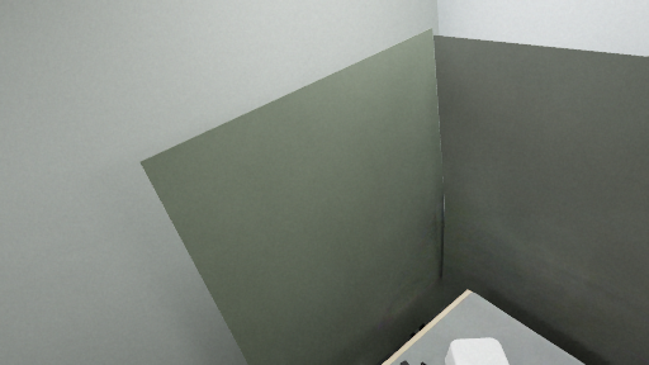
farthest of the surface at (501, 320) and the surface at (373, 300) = the surface at (373, 300)
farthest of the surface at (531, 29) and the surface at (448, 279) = the surface at (448, 279)
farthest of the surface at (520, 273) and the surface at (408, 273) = the surface at (408, 273)
